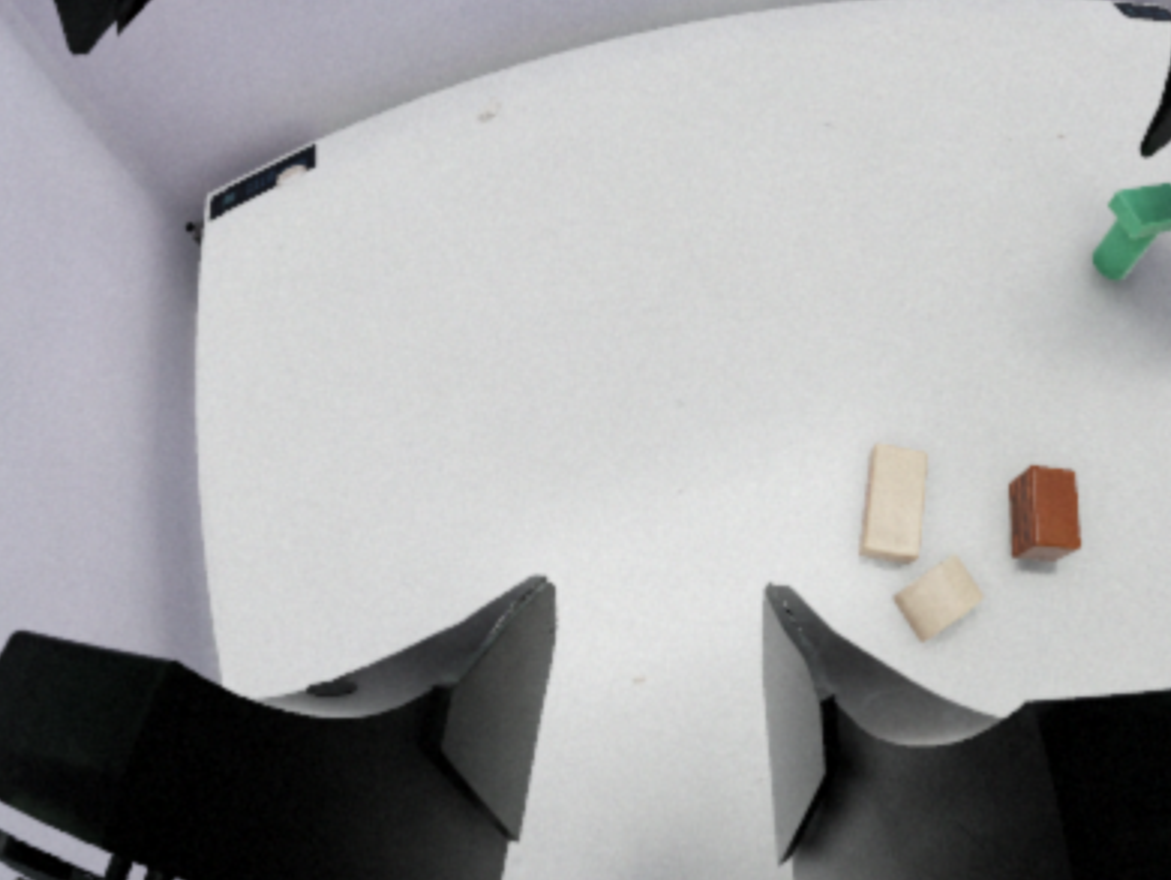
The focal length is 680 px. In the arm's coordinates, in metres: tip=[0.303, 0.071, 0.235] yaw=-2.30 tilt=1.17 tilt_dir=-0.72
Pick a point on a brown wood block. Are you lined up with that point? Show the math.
Brown wood block: pixel (1031, 494)
Going straight down, the gripper lands at: (681, 656)
Offset right in the picture ~ 0.188 m
Offset up in the picture ~ 0.081 m
Picture right, in the arm's axes = (cos(yaw), sin(yaw)) = (cos(-2.30), sin(-2.30)) = (-0.666, -0.746)
Picture up, in the arm's axes = (-sin(yaw), cos(yaw)) = (0.746, -0.666)
Move = offset right * picture right + offset up * picture up = 0.188 * (-0.666, -0.746) + 0.081 * (0.746, -0.666) = (-0.065, -0.194) m
Goal = tip + move = (0.303, 0.071) + (-0.065, -0.194) = (0.238, -0.123) m
Distance to move = sqrt((-0.065)**2 + (-0.194)**2) = 0.205 m
Lined up (within 0.02 m)? 0.205 >= 0.02, so no
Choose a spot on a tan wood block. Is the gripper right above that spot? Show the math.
Tan wood block: pixel (896, 533)
Going straight down, the gripper lands at: (681, 656)
Offset right in the picture ~ 0.111 m
Offset up in the picture ~ 0.063 m
Picture right, in the arm's axes = (cos(yaw), sin(yaw)) = (cos(-2.30), sin(-2.30)) = (-0.666, -0.746)
Picture up, in the arm's axes = (-sin(yaw), cos(yaw)) = (0.746, -0.666)
Move = offset right * picture right + offset up * picture up = 0.111 * (-0.666, -0.746) + 0.063 * (0.746, -0.666) = (-0.027, -0.125) m
Goal = tip + move = (0.303, 0.071) + (-0.027, -0.125) = (0.276, -0.054) m
Distance to move = sqrt((-0.027)**2 + (-0.125)**2) = 0.128 m
Lined up (within 0.02 m)? 0.128 >= 0.02, so no
